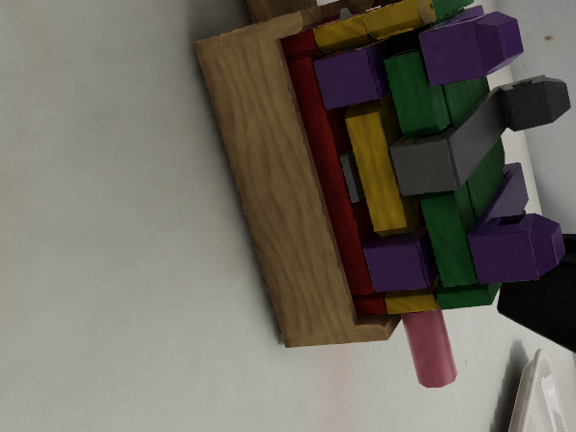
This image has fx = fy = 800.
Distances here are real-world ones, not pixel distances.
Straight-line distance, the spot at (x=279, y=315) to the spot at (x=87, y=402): 0.085 meters.
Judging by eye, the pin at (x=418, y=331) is 0.234 meters from the camera.
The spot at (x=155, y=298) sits 0.197 meters from the camera.
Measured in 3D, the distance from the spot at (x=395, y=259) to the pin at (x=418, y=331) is 0.025 meters.
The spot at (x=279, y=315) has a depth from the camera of 0.245 meters.
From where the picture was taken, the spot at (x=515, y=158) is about 0.606 meters away.
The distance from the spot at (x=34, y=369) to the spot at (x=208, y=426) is 0.063 meters.
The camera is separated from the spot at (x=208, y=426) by 0.209 meters.
